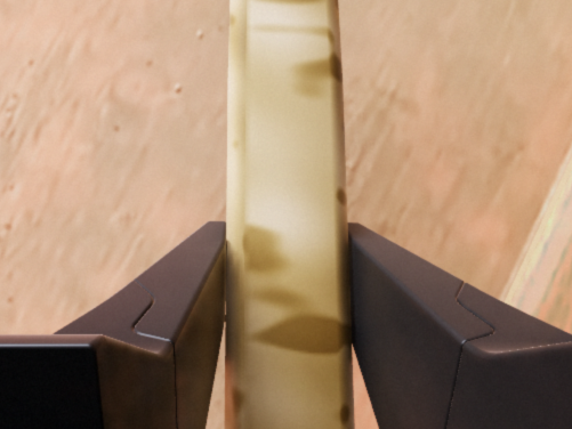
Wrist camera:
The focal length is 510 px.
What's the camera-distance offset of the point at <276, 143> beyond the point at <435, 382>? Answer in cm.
approximately 2.5 cm
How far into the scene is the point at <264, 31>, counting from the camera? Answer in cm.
approximately 9.6 cm
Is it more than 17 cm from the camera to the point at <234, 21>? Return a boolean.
false
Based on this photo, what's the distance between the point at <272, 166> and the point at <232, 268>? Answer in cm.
approximately 2.1 cm
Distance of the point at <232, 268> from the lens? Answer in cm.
approximately 9.6 cm
